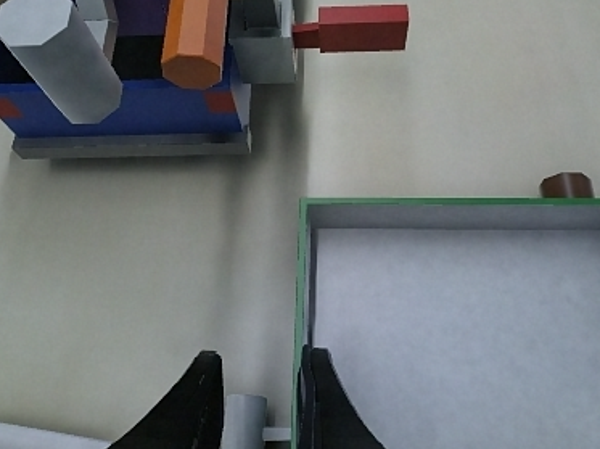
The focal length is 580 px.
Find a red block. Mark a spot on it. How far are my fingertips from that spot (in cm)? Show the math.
Where the fingertips would meet: at (262, 385), depth ≈ 16.5 cm
Red block: at (328, 34), depth ≈ 23.1 cm
Forward = object depth - fingertip depth = 23.1 - 16.5 = 6.6 cm
Right of the fingertips ≈ 2.1 cm
Down from the fingertips ≈ -11.3 cm
Total distance = √(forward² + right² + down²) = √(6.6² + 2.1² + (-11.3)²) = 13.3 cm
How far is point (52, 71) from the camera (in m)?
0.120
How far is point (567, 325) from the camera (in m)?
0.227
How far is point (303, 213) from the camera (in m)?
0.228
